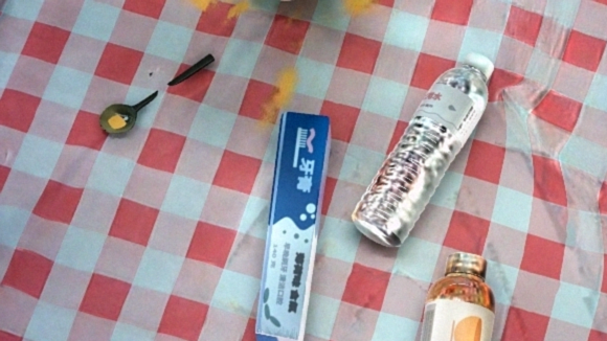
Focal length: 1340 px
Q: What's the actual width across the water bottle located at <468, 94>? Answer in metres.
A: 0.05 metres
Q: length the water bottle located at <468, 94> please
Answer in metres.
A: 0.20 metres
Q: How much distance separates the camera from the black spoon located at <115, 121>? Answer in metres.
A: 1.34 metres
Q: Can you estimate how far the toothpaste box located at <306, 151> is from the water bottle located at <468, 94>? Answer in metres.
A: 0.17 metres
